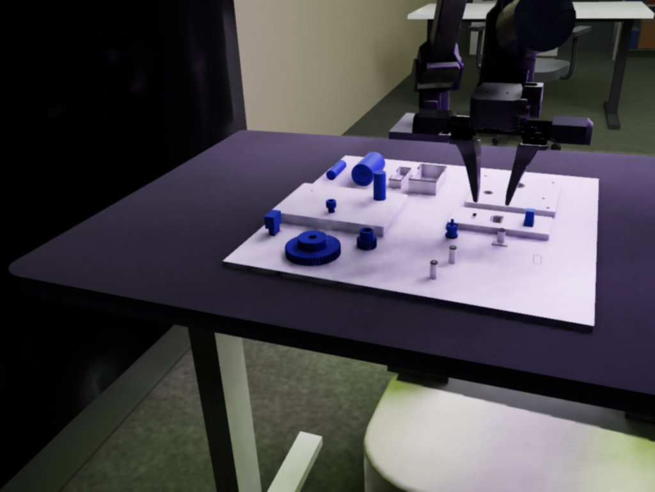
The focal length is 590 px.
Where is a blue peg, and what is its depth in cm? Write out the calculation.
Pixel: (380, 179)
Edges: (379, 170), (379, 200)
Apparent span = 200 - 170 = 30 px
True span ≈ 3.9 cm
Depth = focal length × true span / apparent span = 590 × 3.9 / 30 = 76.7 cm
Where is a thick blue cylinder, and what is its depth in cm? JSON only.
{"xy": [368, 163], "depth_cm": 83.9}
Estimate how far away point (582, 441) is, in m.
1.16
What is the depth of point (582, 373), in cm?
47.8
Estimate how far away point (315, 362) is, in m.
1.88
